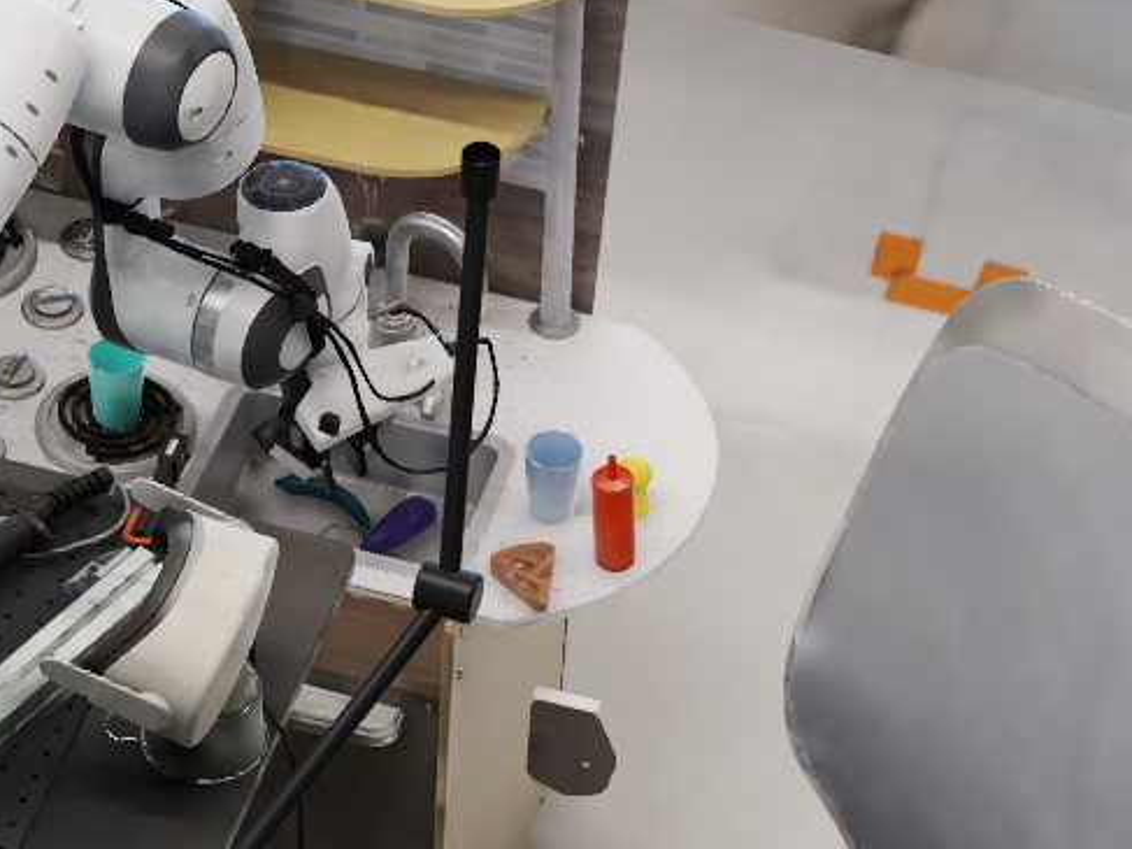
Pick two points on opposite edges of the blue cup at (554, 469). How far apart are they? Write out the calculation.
Physical span: about 7.6 cm
Edge pixels: (554, 430), (554, 522)
Span in pixels = 522 - 430 = 92 px
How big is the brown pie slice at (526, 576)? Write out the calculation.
Physical span: about 4.9 cm
Edge pixels: (493, 576), (553, 576)
Span in pixels = 553 - 493 = 60 px
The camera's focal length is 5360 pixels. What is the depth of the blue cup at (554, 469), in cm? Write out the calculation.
Distance from the camera = focal length * physical span / span in pixels = 5360 * 7.6 / 92 = 442.8 cm
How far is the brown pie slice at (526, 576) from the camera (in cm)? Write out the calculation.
Distance from the camera = focal length * physical span / span in pixels = 5360 * 4.9 / 60 = 437.7 cm
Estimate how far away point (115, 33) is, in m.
3.83
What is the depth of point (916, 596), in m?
4.00
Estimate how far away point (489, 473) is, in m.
4.48
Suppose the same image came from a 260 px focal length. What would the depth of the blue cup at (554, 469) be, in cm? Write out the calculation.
Distance from the camera = focal length * physical span / span in pixels = 260 * 7.6 / 92 = 21.5 cm
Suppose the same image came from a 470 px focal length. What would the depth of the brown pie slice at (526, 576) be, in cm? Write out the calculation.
Distance from the camera = focal length * physical span / span in pixels = 470 * 4.9 / 60 = 38.4 cm
